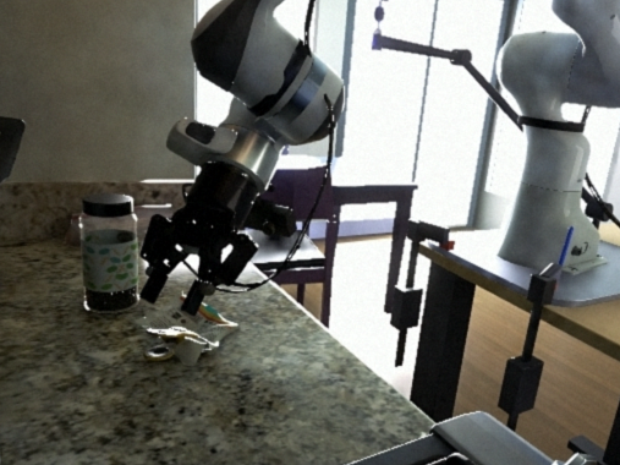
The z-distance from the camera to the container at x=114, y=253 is 0.716 m.
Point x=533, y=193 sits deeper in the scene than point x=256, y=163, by 0.210 m.
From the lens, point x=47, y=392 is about 0.562 m away.
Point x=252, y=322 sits 0.737 m from the camera.
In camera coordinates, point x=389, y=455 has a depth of 0.473 m.
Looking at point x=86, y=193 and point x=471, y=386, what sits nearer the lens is point x=86, y=193.
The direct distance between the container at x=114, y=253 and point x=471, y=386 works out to 1.937 m.
